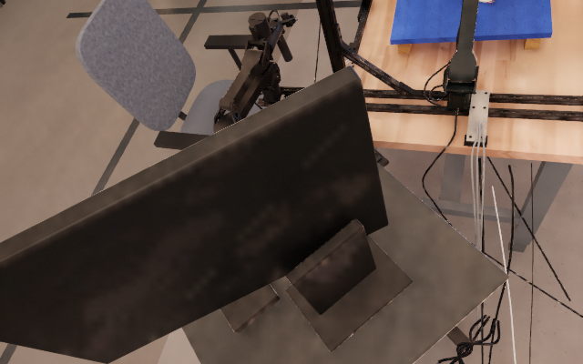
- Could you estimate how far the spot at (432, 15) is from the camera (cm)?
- 137.2 cm
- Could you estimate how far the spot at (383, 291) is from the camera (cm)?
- 93.5 cm
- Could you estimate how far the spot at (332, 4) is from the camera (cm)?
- 111.3 cm
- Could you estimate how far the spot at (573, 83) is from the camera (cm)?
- 120.2 cm
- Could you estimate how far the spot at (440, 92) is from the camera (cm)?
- 128.5 cm
